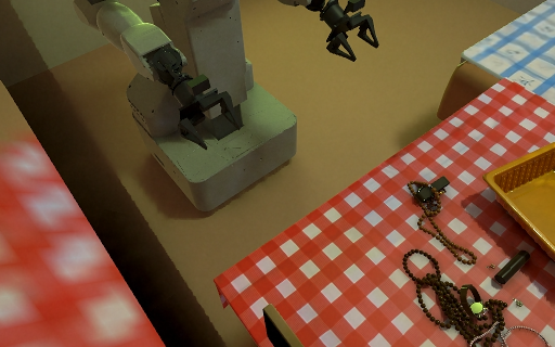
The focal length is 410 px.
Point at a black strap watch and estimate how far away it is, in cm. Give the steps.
Pixel: (443, 182)
Edge pixels: (418, 200), (444, 175)
Size in the image = √((444 - 418)² + (200 - 175)²) = 36 px
True size ≈ 7.2 cm
Depth = focal length · true size / size in the image = 410 · 7.2 / 36 = 82.0 cm
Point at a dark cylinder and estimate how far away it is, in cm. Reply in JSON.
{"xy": [521, 259], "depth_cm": 68.1}
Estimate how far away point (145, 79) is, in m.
1.543
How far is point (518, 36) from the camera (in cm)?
146.9
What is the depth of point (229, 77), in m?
1.365
